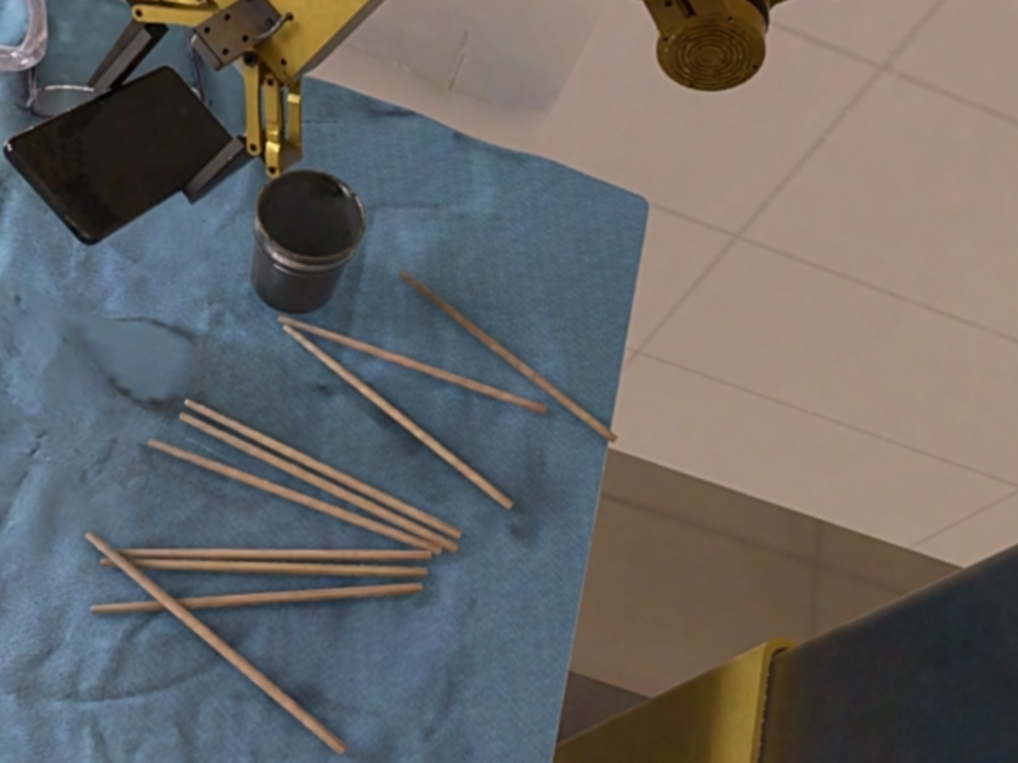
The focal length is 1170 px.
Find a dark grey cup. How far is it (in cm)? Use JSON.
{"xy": [284, 275], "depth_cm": 89.5}
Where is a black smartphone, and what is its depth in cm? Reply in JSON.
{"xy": [122, 175], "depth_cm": 76.2}
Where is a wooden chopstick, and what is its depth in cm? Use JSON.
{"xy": [344, 593], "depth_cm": 85.5}
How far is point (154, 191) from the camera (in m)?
0.775
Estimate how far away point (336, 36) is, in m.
0.699
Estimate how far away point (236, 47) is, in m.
0.696
